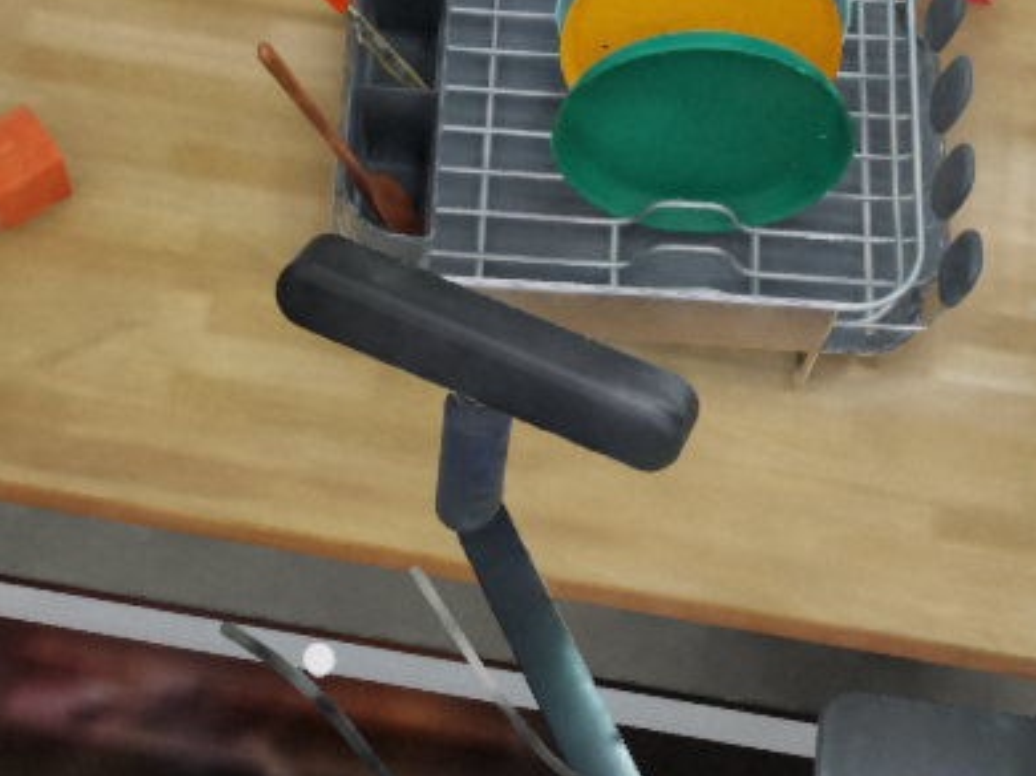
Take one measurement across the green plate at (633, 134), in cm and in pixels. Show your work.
True size ≈ 18.4 cm
Edge pixels: (555, 115), (855, 138)
Size in the image = √((855 - 555)² + (138 - 115)²) = 301 px
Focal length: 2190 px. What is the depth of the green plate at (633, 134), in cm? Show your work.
Distance = focal length · true size / size in the image = 2190 · 18.4 / 301 = 133.9 cm
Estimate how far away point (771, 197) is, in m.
1.397
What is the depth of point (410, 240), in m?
1.268
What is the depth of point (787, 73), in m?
1.306
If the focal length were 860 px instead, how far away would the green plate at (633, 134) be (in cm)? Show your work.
Distance = focal length · true size / size in the image = 860 · 18.4 / 301 = 52.6 cm
